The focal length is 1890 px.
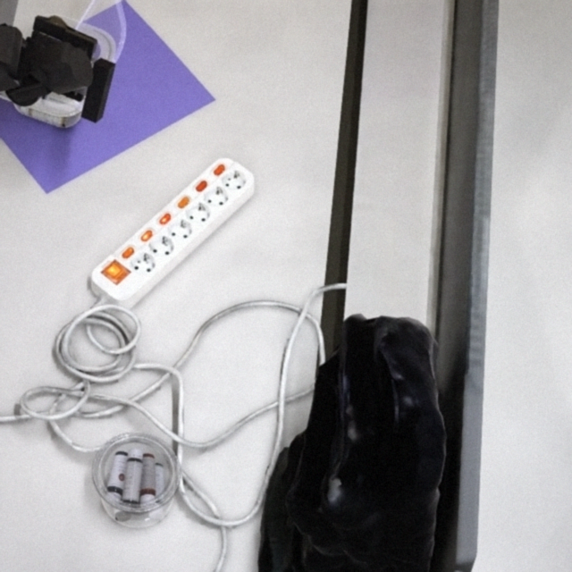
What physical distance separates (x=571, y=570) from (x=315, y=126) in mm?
853

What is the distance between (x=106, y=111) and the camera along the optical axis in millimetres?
3080

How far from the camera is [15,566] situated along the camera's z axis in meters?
2.66

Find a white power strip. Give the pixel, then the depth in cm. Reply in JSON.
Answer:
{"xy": [136, 262], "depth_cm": 290.6}

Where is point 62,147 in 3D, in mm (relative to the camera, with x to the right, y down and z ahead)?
(-360, -222, 3037)

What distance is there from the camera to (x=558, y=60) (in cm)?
318.6

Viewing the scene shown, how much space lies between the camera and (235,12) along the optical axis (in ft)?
10.52

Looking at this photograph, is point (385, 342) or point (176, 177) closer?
point (385, 342)

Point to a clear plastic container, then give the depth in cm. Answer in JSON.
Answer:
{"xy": [152, 517], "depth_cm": 266.8}

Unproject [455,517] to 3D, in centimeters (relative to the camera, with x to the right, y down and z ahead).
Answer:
(20.9, 28.4, 232.6)

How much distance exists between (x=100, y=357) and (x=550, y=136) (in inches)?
32.96

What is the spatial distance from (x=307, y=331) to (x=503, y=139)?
0.49 metres

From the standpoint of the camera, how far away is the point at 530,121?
3.12 m

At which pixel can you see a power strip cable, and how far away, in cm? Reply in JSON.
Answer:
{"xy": [181, 441], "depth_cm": 270.9}

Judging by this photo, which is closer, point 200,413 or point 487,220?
point 487,220

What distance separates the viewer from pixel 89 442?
9.066 feet

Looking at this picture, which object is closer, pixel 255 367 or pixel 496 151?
pixel 255 367

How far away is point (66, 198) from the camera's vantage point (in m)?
2.99

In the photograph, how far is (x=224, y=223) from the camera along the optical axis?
2.98 m

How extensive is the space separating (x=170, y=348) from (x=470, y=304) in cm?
58.1
